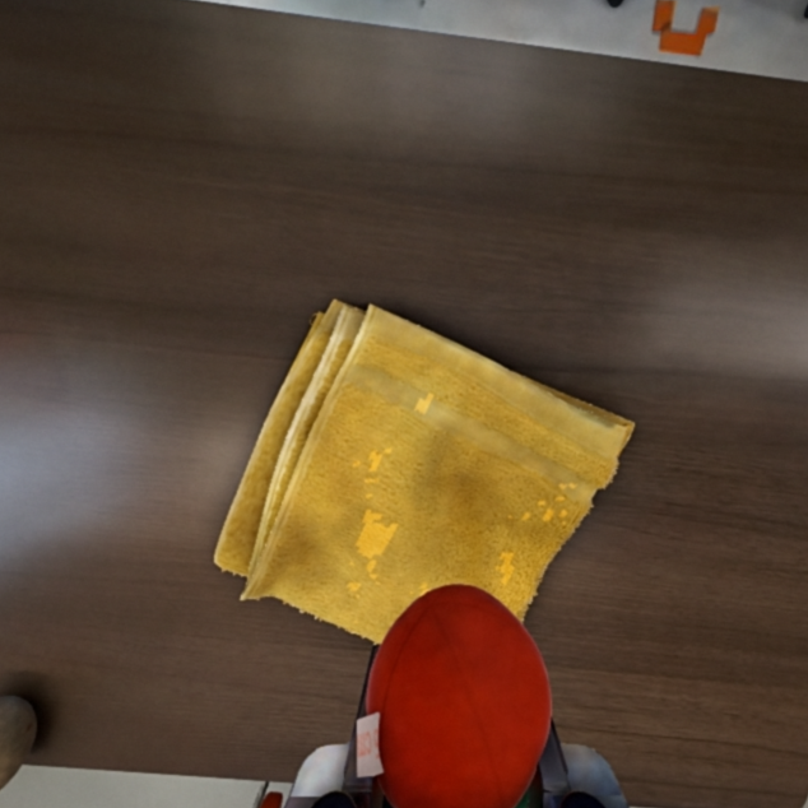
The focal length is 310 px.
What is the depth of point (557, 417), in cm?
15.4
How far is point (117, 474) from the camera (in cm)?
17.9
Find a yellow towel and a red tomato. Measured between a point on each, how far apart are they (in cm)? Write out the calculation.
Yellow towel: at (460, 440), depth ≈ 15.9 cm
Red tomato: at (470, 659), depth ≈ 8.1 cm
Difference in the image plane ≈ 4.7 cm
Depth difference = 15.9 − 8.1 = 7.8 cm
Distance = √(difference in the image plane² + depth difference²) = √(4.7² + 7.8²) = 9.1 cm
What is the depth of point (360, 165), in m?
0.158
